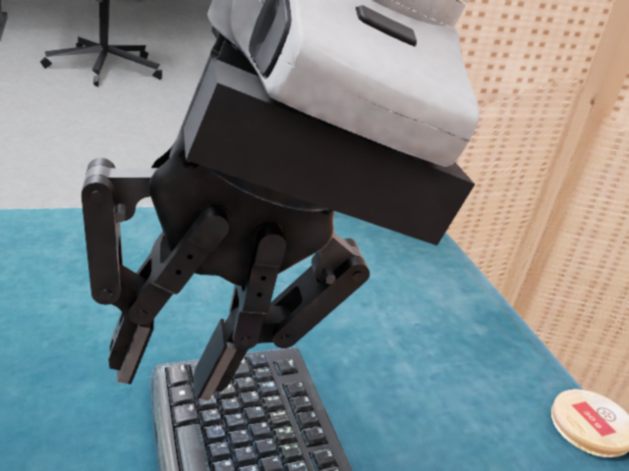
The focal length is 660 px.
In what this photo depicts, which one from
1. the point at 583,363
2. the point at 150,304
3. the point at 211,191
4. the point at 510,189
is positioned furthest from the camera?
the point at 583,363

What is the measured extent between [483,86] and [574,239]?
398 mm

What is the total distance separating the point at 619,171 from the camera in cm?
117.3

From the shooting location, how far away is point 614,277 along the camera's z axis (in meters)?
1.270

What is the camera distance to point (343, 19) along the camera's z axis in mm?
193

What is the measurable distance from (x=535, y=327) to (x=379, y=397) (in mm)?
802

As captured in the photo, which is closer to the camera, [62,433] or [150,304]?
[150,304]

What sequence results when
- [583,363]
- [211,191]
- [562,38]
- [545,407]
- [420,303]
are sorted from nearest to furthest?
[211,191], [545,407], [420,303], [562,38], [583,363]

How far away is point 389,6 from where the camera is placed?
21.5 centimetres

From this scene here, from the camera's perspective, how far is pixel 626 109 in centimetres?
112.2

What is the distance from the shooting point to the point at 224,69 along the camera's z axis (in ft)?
0.655

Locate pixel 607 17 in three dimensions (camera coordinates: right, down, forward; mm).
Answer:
(461, -344, 1044)

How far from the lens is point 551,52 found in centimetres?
104.2

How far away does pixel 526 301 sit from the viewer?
4.361 ft

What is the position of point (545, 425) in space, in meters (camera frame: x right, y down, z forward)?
(0.229, 0.188, 0.656)

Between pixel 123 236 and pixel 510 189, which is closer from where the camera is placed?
pixel 123 236

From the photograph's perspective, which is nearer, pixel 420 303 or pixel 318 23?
pixel 318 23

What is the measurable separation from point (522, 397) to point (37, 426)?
0.466 m

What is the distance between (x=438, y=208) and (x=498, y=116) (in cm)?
90.8

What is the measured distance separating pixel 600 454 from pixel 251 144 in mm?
570

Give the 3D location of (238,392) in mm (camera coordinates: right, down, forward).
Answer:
(-70, 144, 608)

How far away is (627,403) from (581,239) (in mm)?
412

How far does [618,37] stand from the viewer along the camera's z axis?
42.04 inches
